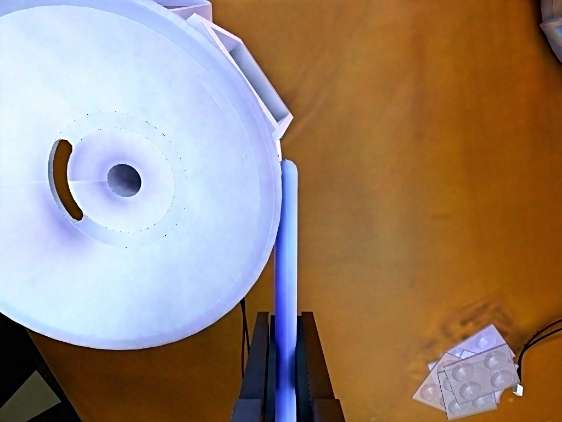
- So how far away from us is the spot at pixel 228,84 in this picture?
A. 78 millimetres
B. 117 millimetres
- A.
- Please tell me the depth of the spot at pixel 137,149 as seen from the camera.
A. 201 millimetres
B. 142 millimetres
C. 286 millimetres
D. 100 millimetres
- D.
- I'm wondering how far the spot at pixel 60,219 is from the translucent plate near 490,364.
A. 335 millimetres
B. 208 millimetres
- B.
